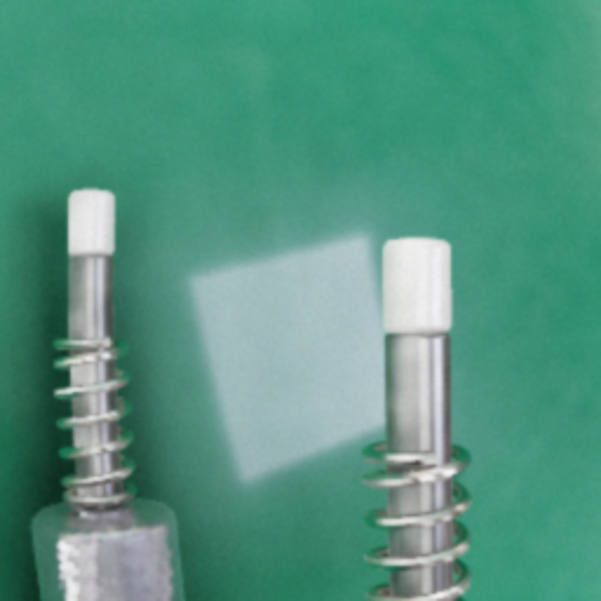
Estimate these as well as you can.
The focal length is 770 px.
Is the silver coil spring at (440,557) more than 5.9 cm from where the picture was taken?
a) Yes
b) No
a)
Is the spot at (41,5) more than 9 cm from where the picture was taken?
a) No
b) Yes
b)
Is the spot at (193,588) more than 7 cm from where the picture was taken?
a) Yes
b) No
a)
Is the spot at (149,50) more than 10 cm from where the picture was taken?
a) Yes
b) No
a)
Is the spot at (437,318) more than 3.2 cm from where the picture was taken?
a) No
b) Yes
b)
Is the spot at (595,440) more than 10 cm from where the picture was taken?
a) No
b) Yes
b)
